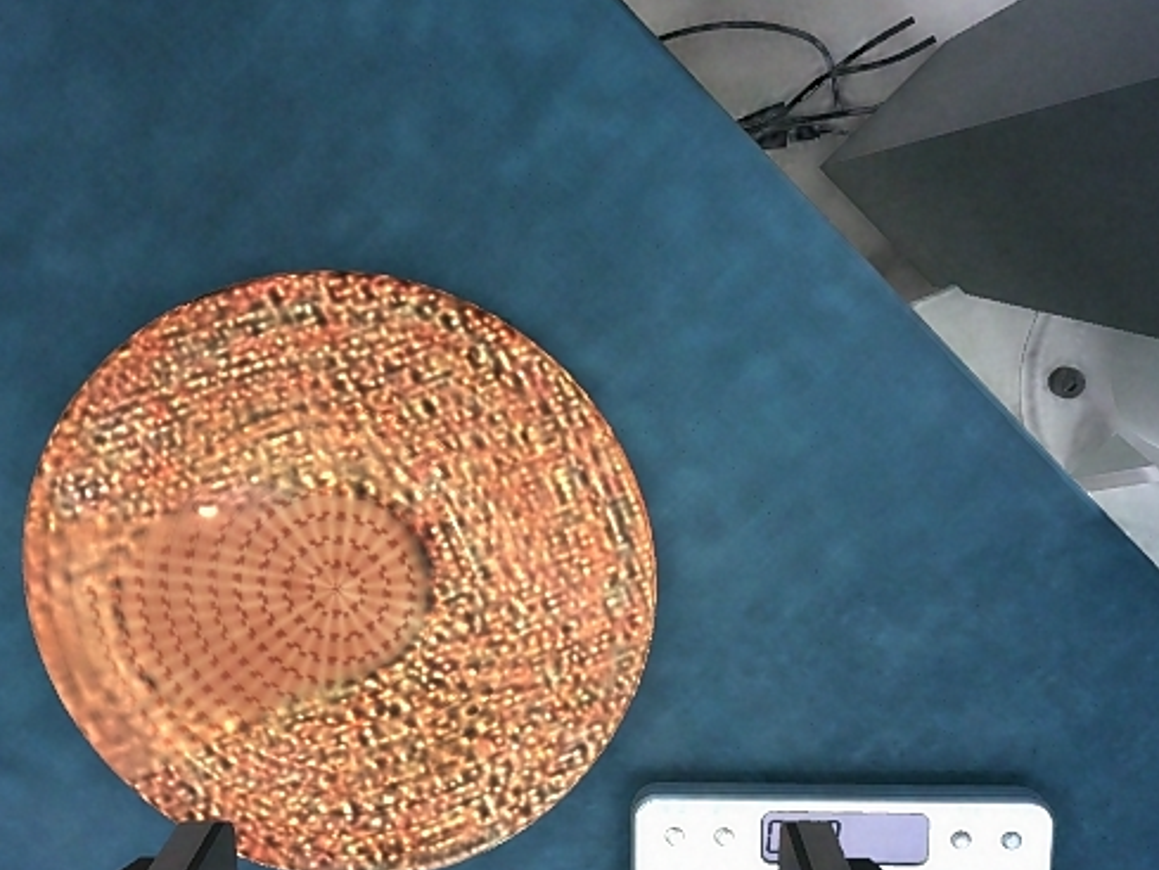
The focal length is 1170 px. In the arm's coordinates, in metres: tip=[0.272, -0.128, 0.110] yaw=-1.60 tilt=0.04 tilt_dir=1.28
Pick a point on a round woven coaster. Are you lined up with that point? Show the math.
Round woven coaster: pixel (463, 636)
Spot straight below the gripper: (555, 614)
Gap right in the picture ≈ -0.023 m
Gap up in the picture ≈ -0.006 m
Picture right, in the arm's axes = (cos(yaw), sin(yaw)) = (cos(-1.60), sin(-1.60)) = (-0.029, -1.000)
Picture up, in the arm's axes = (-sin(yaw), cos(yaw)) = (1.000, -0.029)
Move = gap right × picture right + gap up × picture up = -0.023 × (-0.029, -1.000) + (-0.006) × (1.000, -0.029) = (-0.005, 0.023) m
New position = tip + move = (0.272, -0.128) + (-0.005, 0.023) = (0.267, -0.105) m
Length of the move = √((-0.005)² + 0.023²) = 0.024 m
Lined up (within 0.02 m)? 0.024 ≥ 0.02, so no
